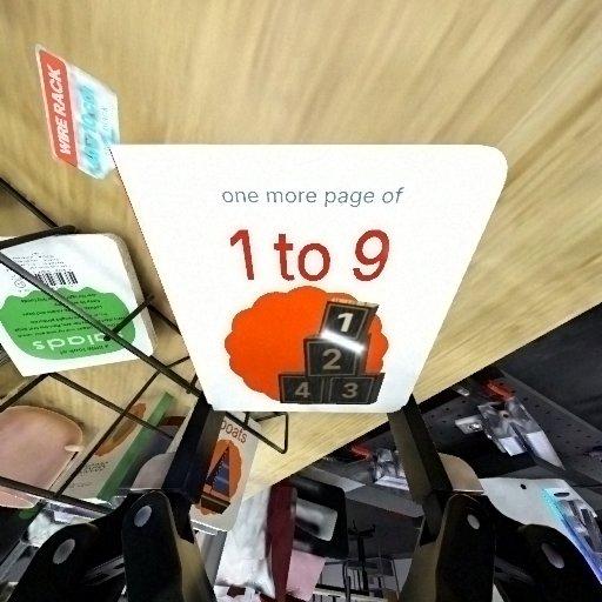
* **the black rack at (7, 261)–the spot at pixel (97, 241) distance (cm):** 4.0
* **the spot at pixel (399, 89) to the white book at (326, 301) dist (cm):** 11.4
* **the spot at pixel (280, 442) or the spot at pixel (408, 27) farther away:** spot at pixel (280, 442)
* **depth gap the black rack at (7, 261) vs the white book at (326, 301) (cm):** 4.3
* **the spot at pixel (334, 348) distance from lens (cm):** 7.5
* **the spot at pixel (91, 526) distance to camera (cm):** 6.2
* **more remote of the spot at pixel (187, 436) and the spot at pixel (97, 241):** spot at pixel (97, 241)
